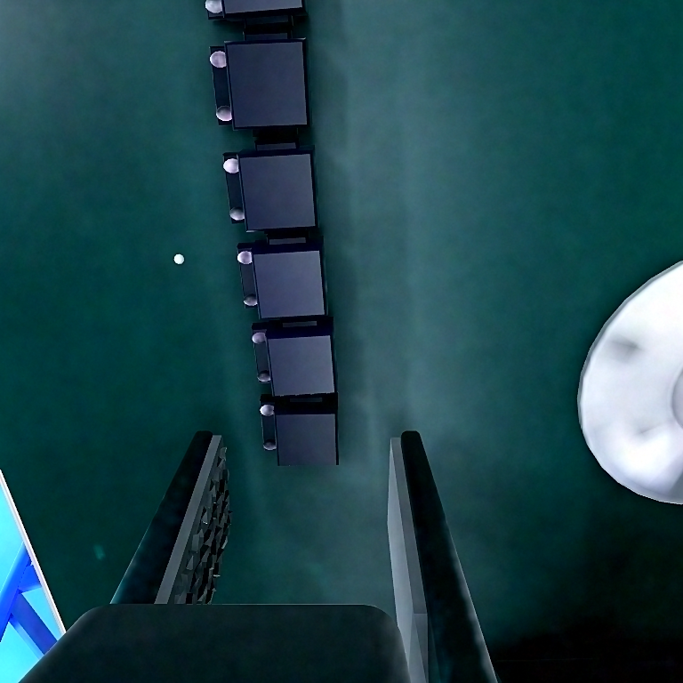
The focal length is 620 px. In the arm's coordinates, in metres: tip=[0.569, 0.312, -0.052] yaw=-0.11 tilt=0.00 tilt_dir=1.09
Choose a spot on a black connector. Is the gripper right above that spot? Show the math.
Black connector: at (259, 92)
Spot straight below the gripper: (309, 464)
Gap right in the picture ≈ -0.008 m
Gap up in the picture ≈ 0.083 m
Picture right, in the arm's axes = (cos(yaw), sin(yaw)) = (cos(-0.11), sin(-0.11)) = (0.994, -0.110)
Picture up, in the arm's axes = (-sin(yaw), cos(yaw)) = (0.110, 0.994)
Move = gap right × picture right + gap up × picture up = -0.008 × (0.994, -0.110) + 0.083 × (0.110, 0.994) = (0.001, 0.083) m
New position = tip + move = (0.569, 0.312) + (0.001, 0.083) = (0.570, 0.395) m
Length of the move = √(0.001² + 0.083²) = 0.083 m
Lined up (within 0.02 m)? 0.083 ≥ 0.02, so no
